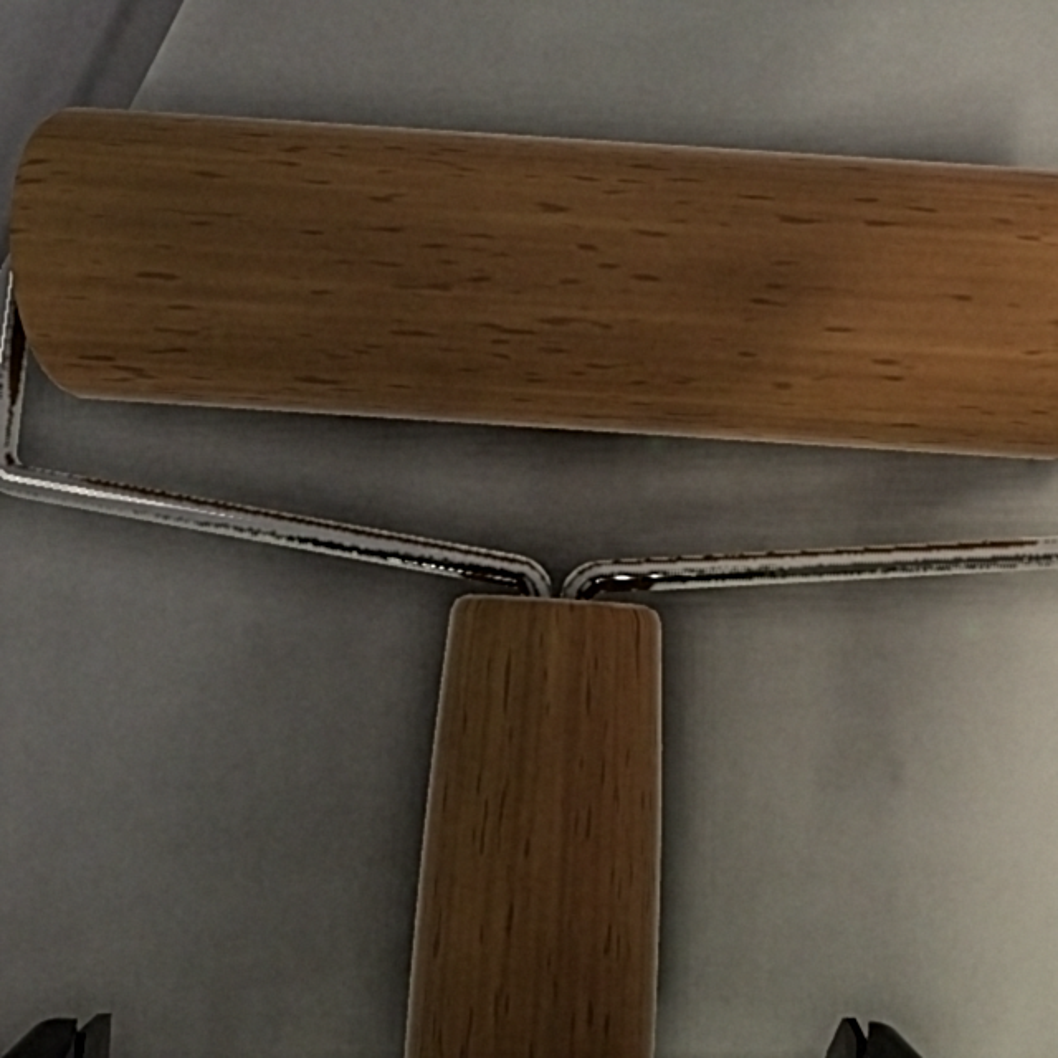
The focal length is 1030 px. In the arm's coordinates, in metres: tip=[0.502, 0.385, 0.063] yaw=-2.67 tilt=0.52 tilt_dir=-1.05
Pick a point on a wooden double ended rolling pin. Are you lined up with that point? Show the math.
Wooden double ended rolling pin: pixel (870, 313)
Spot straight below the gripper: (478, 996)
Gap right in the image: about 0.035 m
Gap up in the image: about 0.070 m
Image right, in the arm's axes = (cos(yaw), sin(yaw)) = (cos(-2.67), sin(-2.67)) = (-0.891, -0.454)
Image up, in the arm's axes = (-sin(yaw), cos(yaw)) = (0.454, -0.891)
Move = gap right * image right + gap up * image up = 0.035 * (-0.891, -0.454) + 0.070 * (0.454, -0.891) = (0.001, -0.078) m
New position = tip + move = (0.502, 0.385) + (0.001, -0.078) = (0.503, 0.307) m
Length of the move = sqrt(0.001^2 + (-0.078)^2) = 0.078 m
Lined up (within 0.02 m)? 0.078 >= 0.02, so no
